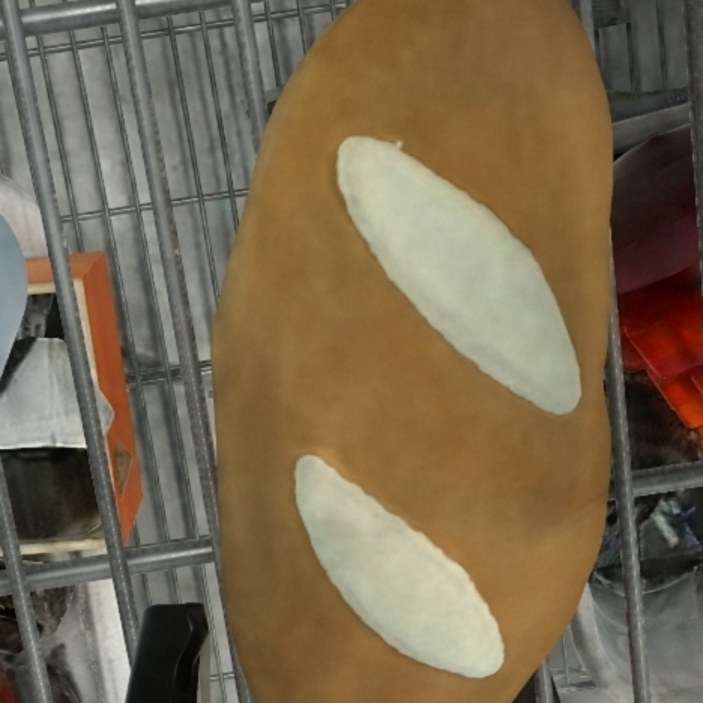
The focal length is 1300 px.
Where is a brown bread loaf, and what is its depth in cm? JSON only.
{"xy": [473, 90], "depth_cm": 18.5}
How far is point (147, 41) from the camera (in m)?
0.930
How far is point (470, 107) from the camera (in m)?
0.184
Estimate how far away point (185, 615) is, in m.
0.151
